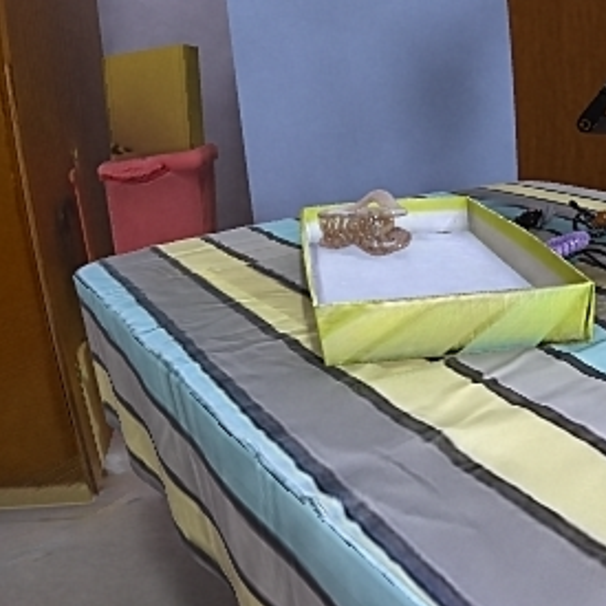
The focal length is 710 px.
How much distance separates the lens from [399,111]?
4.049 ft

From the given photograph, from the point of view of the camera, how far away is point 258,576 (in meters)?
0.325

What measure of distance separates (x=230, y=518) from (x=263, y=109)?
0.984m

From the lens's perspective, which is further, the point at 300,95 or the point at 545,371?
the point at 300,95

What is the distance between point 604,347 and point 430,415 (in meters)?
0.122

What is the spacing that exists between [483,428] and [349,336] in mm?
97

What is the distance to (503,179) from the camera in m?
1.285

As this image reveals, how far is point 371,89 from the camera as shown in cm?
121.9

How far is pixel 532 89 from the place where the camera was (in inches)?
86.48

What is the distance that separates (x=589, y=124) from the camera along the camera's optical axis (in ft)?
1.275

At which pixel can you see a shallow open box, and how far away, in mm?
(439,287), 474 mm

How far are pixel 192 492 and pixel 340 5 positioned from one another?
99.6 centimetres

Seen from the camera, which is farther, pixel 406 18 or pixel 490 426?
pixel 406 18

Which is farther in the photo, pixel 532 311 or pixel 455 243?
pixel 455 243

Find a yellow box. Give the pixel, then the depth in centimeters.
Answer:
(164, 106), 122.1 centimeters

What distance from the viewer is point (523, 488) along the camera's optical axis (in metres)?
0.245

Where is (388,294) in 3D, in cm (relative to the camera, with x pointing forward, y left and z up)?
(46.9, -5.7, 0.6)

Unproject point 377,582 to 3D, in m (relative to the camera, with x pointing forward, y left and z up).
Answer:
(0.208, -0.024, -0.087)

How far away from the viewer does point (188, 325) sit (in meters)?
0.448
